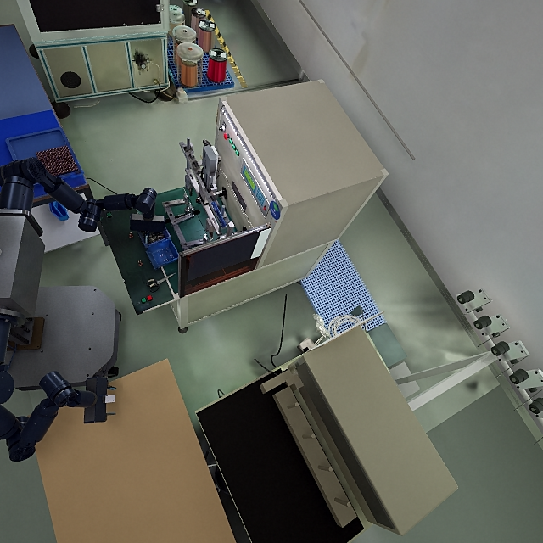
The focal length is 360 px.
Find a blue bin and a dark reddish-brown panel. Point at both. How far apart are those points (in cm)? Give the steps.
Blue bin: pixel (165, 244), depth: about 191.6 cm
Dark reddish-brown panel: pixel (219, 275), depth: about 182.0 cm
Difference in the image plane: about 33.5 cm
Depth difference = 191.6 - 182.0 = 9.6 cm
Total distance = sqrt(difference in the image plane^2 + depth difference^2) = sqrt(33.5^2 + 9.6^2) = 34.8 cm
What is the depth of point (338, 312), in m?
2.77
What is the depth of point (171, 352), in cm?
242.0
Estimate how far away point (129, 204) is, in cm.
161.8
